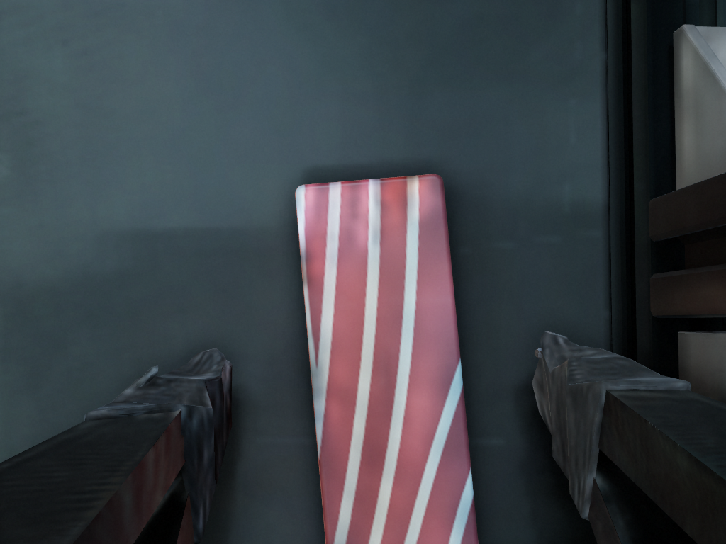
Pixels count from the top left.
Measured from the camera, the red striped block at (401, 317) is 0.148 m away.
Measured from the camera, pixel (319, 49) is 0.161 m away.
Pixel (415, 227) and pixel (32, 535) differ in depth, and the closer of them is pixel (32, 535).
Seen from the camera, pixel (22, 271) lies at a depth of 0.156 m.
